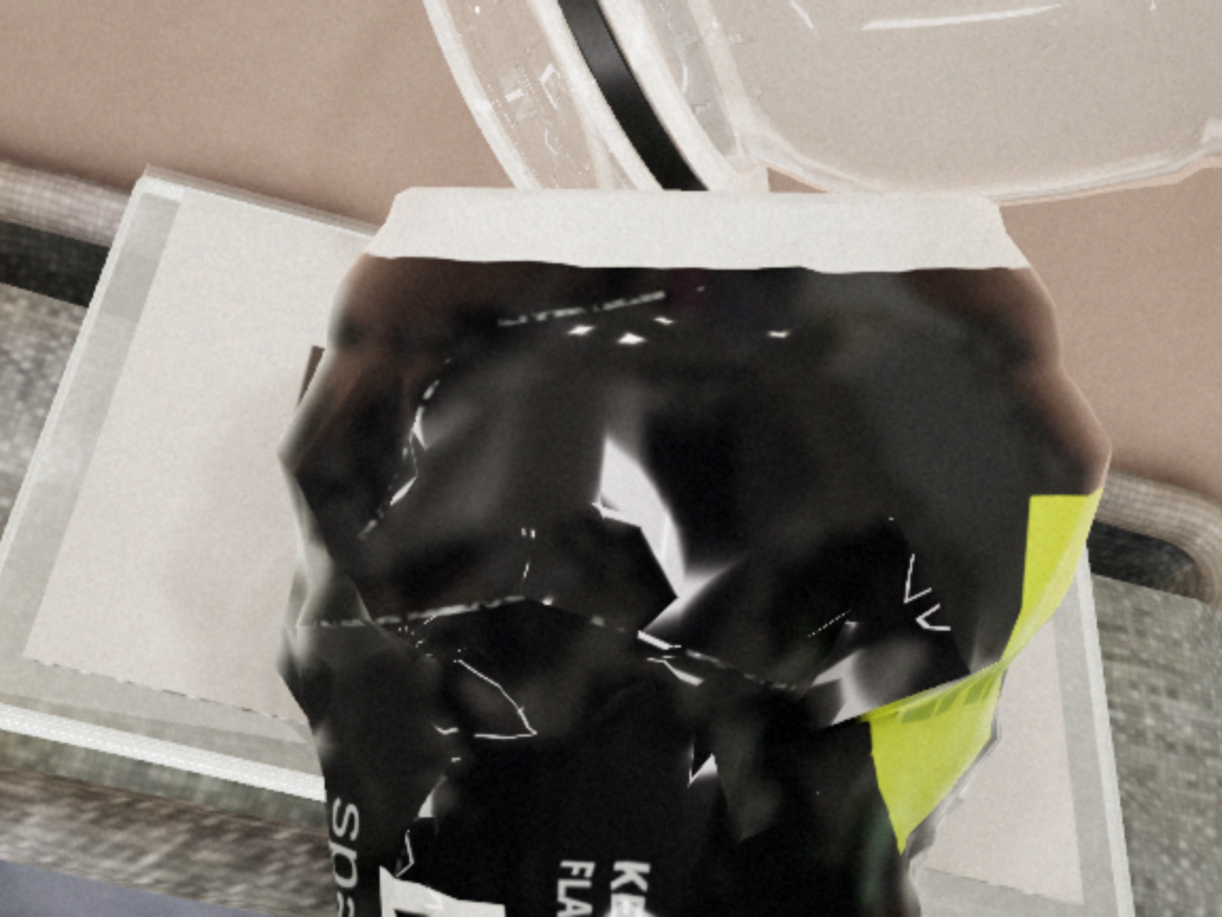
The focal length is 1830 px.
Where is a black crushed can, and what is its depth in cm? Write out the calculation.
Pixel: (520, 425)
Edges: (297, 550), (1079, 558)
Apparent span = sqrt((1079 - 297)^2 + (558 - 550)^2) = 782 px
Actual span ≈ 5.4 cm
Distance = focal length * actual span / apparent span = 1830 * 5.4 / 782 = 12.6 cm
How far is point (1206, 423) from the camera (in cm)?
24.6
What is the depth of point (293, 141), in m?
0.228
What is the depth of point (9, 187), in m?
0.227
